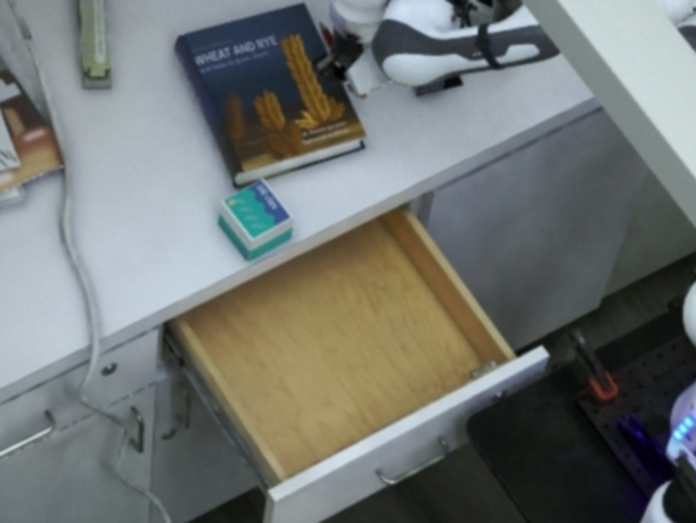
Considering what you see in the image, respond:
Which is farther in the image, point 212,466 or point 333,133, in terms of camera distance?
point 212,466

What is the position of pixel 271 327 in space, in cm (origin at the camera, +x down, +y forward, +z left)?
(9.3, 356.7, 10.8)

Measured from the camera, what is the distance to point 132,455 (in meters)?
3.726

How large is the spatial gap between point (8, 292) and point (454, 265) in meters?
0.762

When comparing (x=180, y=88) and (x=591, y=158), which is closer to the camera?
(x=180, y=88)

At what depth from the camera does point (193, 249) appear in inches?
135.35

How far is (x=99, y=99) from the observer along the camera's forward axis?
354.6cm

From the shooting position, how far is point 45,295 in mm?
3382

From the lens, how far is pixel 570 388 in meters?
3.468

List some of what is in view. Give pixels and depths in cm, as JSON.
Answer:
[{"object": "thick book", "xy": [266, 91], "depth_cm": 352.4}, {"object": "magazine", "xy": [31, 152], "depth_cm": 346.7}]

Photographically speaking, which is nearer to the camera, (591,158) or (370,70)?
(370,70)

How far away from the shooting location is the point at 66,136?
3511mm

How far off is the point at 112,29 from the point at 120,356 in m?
0.490

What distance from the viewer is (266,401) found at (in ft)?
11.511

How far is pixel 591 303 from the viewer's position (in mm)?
4308

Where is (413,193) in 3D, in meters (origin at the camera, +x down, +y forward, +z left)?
(-0.094, 3.542, -0.091)

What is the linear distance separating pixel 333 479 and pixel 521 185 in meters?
0.602

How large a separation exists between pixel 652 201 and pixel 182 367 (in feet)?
3.173
